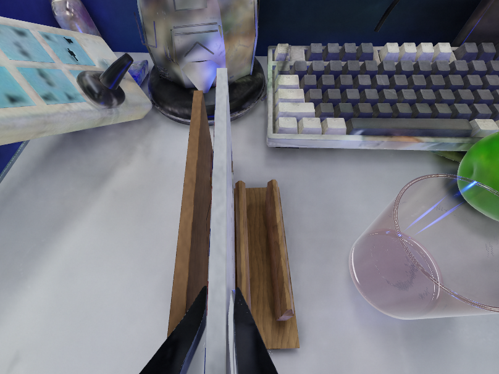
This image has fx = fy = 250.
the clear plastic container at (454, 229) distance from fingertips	18 cm
